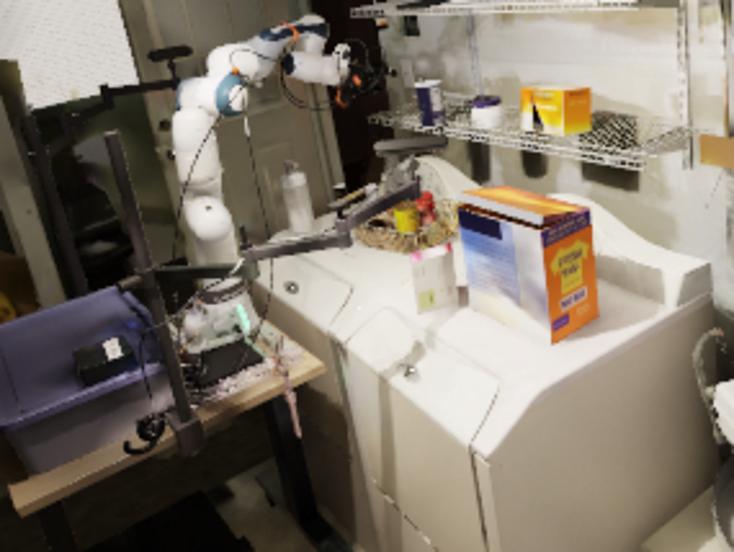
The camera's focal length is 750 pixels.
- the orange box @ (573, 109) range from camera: 6.3 feet
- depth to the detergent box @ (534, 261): 5.2 feet
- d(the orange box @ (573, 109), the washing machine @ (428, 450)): 3.0 feet
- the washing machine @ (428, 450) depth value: 5.7 feet
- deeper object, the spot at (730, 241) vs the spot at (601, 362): The spot at (730, 241)
